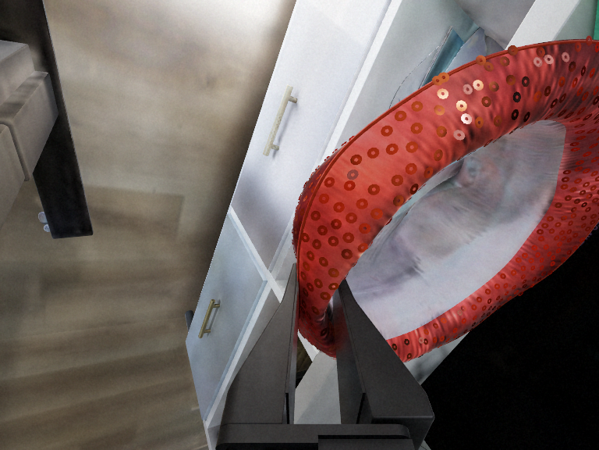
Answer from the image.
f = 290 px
What distance separates the drawer at (213, 322) from the camera?
Answer:
0.784 meters
What is the depth value of point (345, 30)?
Answer:
0.452 meters
Point (217, 275) is how far from the camera?
Answer:
0.790 meters
Going by depth from the camera, is point (304, 51) the nearer one relative to point (192, 332)? Return a boolean.
Answer:
true
